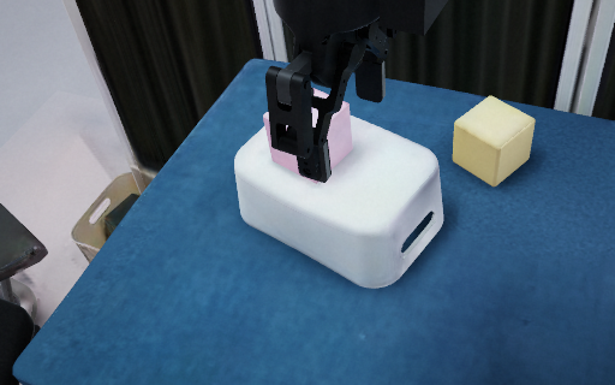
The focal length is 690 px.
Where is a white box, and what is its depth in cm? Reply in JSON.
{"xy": [369, 197], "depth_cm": 75.7}
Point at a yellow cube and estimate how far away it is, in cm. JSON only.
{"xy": [491, 130], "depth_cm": 83.7}
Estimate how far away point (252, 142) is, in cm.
83.9
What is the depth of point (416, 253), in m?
0.806
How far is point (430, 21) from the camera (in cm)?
36.1
